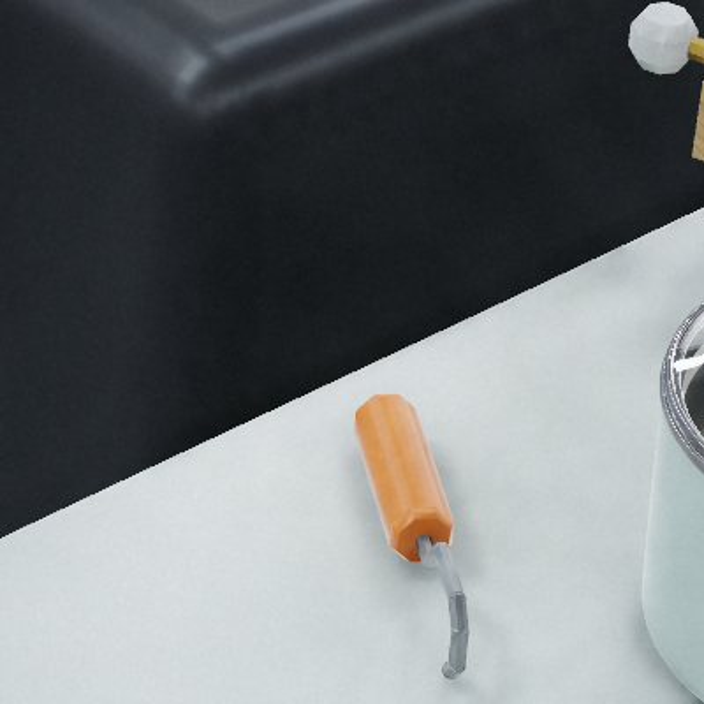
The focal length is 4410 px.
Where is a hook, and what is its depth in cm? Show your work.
Position in the image: (410, 465)
Edge pixels: (389, 544), (453, 523)
Size in the image = sqrt((453 - 389)**2 + (544 - 523)**2) = 67 px
True size ~ 2.3 cm
Depth = focal length * true size / size in the image = 4410 * 2.3 / 67 = 151.4 cm
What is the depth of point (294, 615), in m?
1.493
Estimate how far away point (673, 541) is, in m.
1.453
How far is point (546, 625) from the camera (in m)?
1.502
